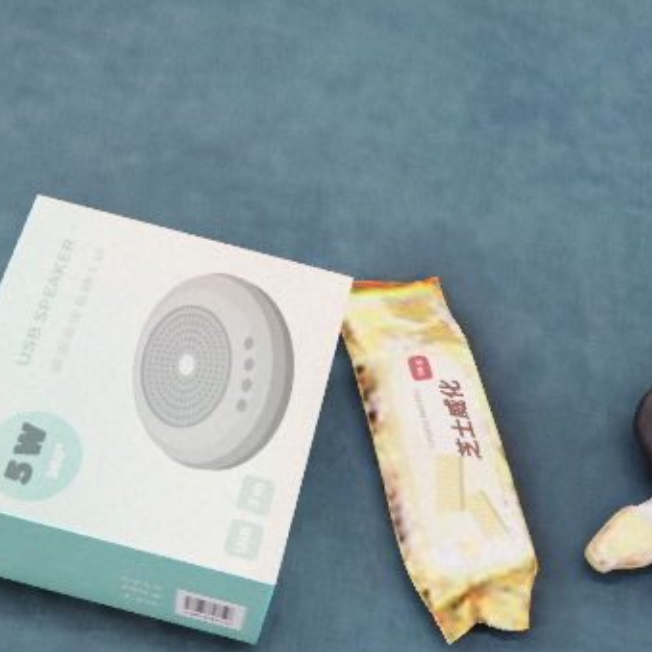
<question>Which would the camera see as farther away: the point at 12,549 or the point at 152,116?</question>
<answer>The point at 152,116 is further.</answer>
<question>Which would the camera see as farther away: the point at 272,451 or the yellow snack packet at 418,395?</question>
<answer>The yellow snack packet at 418,395 is further.</answer>
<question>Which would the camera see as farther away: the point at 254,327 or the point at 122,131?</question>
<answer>The point at 122,131 is further.</answer>
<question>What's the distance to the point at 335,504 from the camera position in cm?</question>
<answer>It's 69.3 cm away.</answer>
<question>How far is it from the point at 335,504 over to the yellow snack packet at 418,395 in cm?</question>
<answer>My estimate is 7.3 cm.</answer>
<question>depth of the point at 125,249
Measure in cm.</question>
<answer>About 64.1 cm.</answer>
